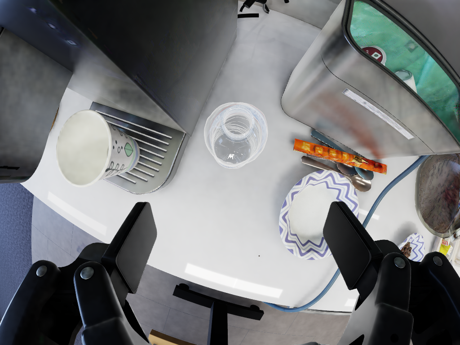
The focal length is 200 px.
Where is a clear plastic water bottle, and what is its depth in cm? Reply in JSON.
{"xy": [231, 139], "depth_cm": 15.6}
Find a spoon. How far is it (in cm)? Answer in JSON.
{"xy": [327, 142], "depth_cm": 32.2}
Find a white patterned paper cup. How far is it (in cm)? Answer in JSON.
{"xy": [80, 136], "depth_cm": 21.4}
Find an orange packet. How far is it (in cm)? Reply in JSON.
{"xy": [361, 162], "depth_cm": 30.9}
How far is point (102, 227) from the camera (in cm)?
33.2
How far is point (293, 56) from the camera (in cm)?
33.8
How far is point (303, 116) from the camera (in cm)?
30.6
